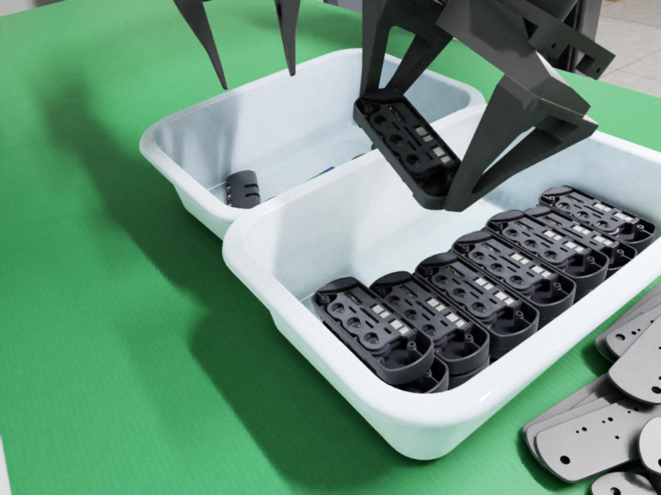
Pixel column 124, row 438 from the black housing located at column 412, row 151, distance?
251 mm
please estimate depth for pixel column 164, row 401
363 mm
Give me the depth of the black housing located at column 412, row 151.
299 mm
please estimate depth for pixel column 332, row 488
302 mm
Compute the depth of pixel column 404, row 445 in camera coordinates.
292 mm
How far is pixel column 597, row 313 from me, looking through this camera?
274 mm
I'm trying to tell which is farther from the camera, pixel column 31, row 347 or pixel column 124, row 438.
pixel column 31, row 347
